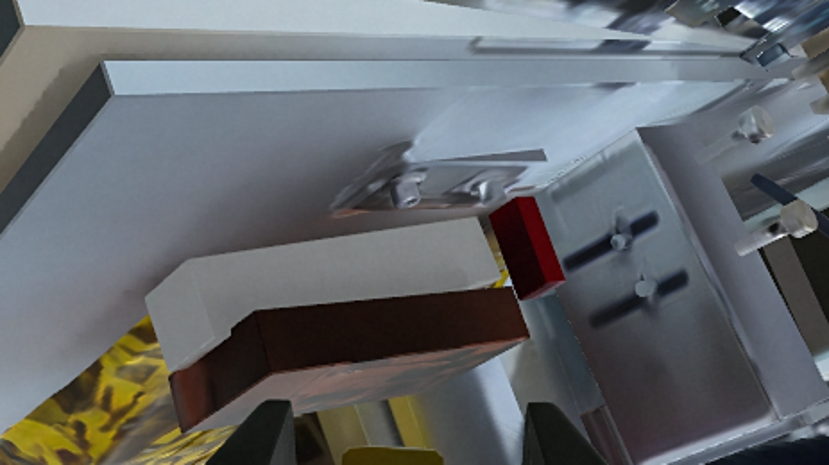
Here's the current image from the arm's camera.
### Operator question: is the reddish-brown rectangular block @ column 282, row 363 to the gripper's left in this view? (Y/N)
Y.

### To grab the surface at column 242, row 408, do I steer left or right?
Left.

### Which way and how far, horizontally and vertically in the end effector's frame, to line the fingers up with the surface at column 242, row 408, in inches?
Left: 1.7 in; down: 4.0 in.

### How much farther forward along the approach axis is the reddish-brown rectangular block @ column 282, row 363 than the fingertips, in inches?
4.3 in.

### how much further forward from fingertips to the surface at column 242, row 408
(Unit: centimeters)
12.1 cm.

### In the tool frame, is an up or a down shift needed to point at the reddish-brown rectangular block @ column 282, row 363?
Down.

